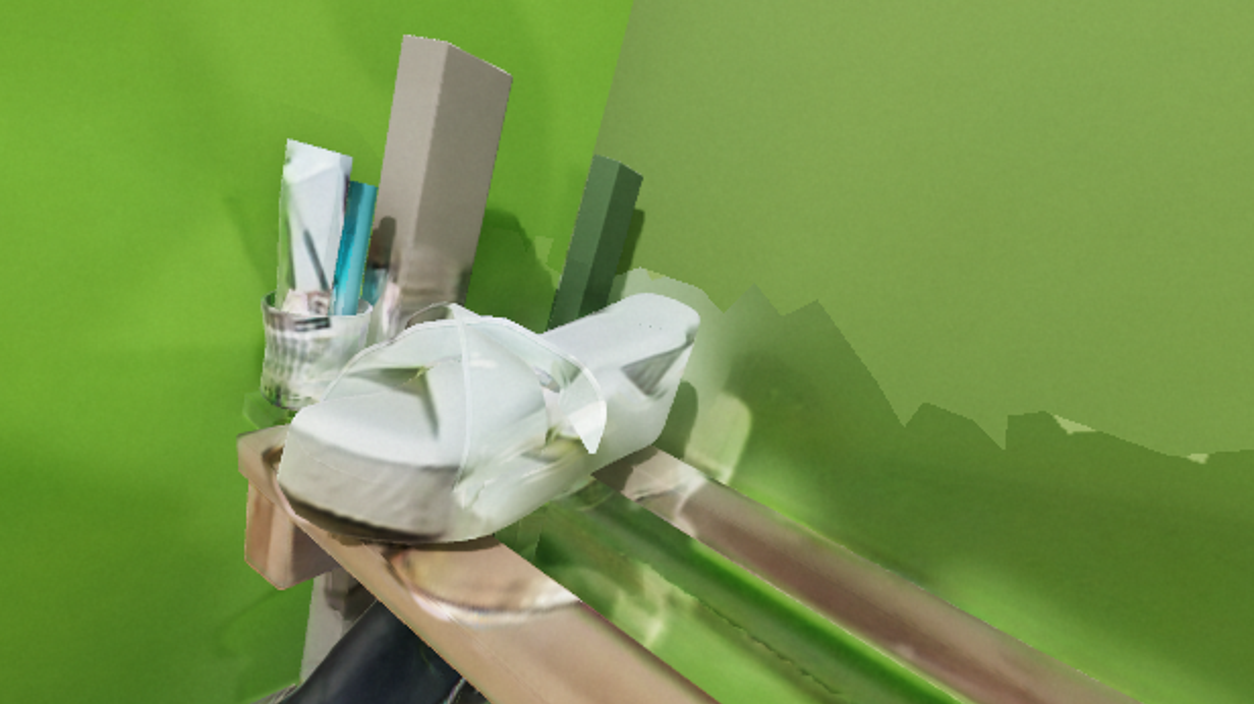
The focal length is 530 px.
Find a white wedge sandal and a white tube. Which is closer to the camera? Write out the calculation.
White wedge sandal: pixel (524, 395), depth ≈ 22.4 cm
White tube: pixel (304, 204), depth ≈ 25.2 cm
Compare the depths: 22.4 < 25.2
Closer to the camera: white wedge sandal
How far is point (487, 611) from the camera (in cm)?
19.3
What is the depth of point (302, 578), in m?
0.27
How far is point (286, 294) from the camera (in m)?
0.27
